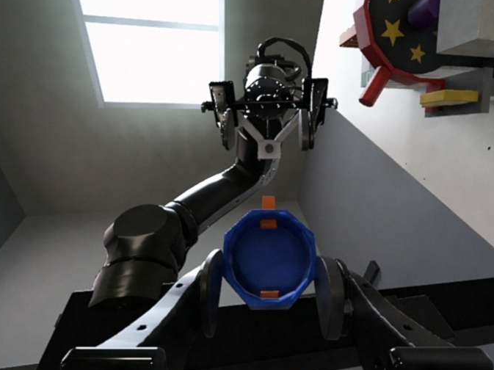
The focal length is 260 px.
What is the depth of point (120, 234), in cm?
33.5
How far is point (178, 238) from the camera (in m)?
0.36
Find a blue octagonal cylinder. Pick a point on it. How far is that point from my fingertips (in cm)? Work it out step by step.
Where the fingertips would meet: pixel (270, 259), depth: about 17.7 cm
Blue octagonal cylinder: pixel (270, 263), depth: about 18.6 cm
Forward = object depth - fingertip depth = 18.6 - 17.7 = 0.9 cm
Right of the fingertips: about 0.0 cm
Down from the fingertips: about 0.6 cm
Straight-line distance = sqrt(forward^2 + right^2 + down^2) = sqrt(0.9^2 + 0.0^2 + 0.6^2) = 1.1 cm
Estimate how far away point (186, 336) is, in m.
0.13
